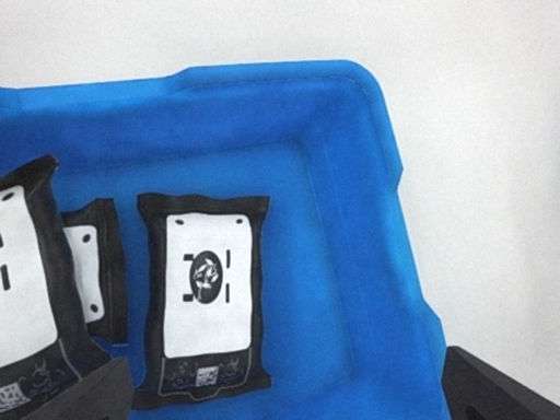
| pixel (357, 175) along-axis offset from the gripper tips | 0.160m |
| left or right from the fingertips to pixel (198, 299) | left |
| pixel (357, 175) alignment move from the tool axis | right 0.047m, up 0.008m |
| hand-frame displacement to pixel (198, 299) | left 0.052m, down 0.053m, forward 0.109m |
